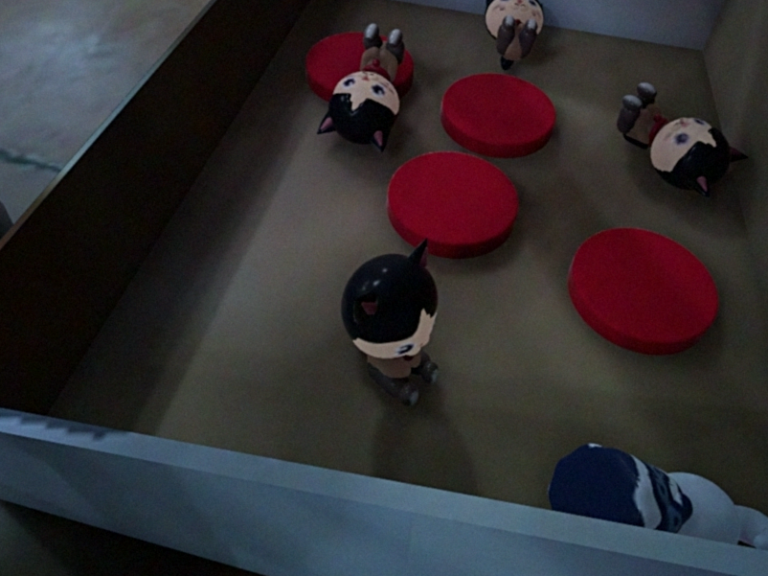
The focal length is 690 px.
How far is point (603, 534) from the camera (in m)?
0.10
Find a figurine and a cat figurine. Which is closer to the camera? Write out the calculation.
Figurine: pixel (507, 19), depth: about 27.9 cm
Cat figurine: pixel (386, 291), depth: about 16.4 cm
Comparison: 16.4 < 27.9
Closer: cat figurine
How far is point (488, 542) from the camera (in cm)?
11.0
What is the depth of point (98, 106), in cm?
83.9
